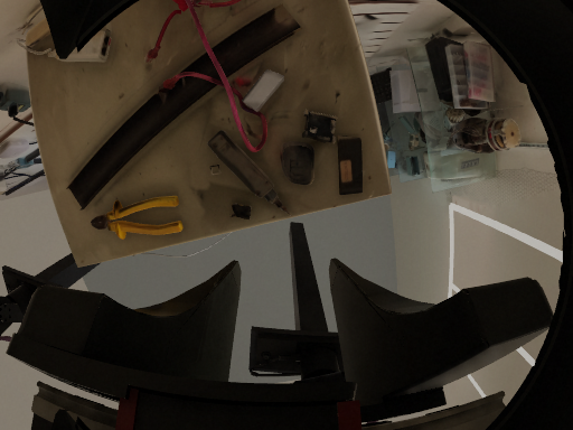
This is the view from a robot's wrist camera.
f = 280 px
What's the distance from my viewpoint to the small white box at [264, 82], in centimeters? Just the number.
31.8
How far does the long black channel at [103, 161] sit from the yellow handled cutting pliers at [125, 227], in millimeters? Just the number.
109
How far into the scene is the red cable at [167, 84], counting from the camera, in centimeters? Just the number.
31.1
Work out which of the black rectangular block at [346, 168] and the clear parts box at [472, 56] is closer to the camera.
black rectangular block
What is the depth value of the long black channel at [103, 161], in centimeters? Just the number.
35.7
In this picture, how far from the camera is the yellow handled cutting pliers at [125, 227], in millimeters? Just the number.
365
